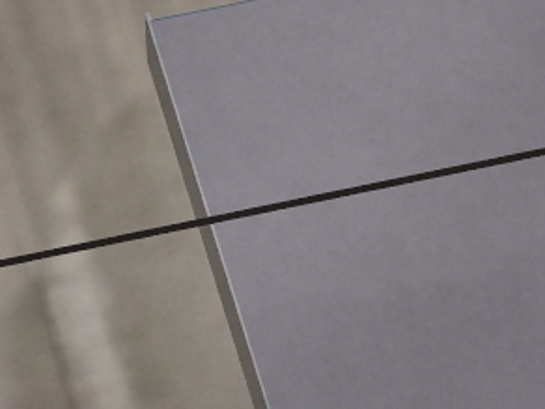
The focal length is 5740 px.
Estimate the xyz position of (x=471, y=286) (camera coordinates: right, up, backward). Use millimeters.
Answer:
(78, -32, -2259)

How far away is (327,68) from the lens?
2.328 metres

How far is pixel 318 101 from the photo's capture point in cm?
231.8

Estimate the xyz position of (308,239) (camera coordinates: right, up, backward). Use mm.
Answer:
(14, -14, -2274)

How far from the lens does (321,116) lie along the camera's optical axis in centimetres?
231.3

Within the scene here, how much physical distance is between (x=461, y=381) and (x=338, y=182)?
0.110m

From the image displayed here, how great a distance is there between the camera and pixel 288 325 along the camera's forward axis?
2248 millimetres

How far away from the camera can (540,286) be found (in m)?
2.258

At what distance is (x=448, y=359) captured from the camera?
7.339 feet

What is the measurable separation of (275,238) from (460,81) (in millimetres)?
109

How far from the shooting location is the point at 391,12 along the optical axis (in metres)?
2.346

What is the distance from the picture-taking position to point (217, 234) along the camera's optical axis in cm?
227.6

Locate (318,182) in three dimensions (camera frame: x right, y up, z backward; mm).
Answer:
(18, 9, -2292)

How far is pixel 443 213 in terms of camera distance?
2.281 metres
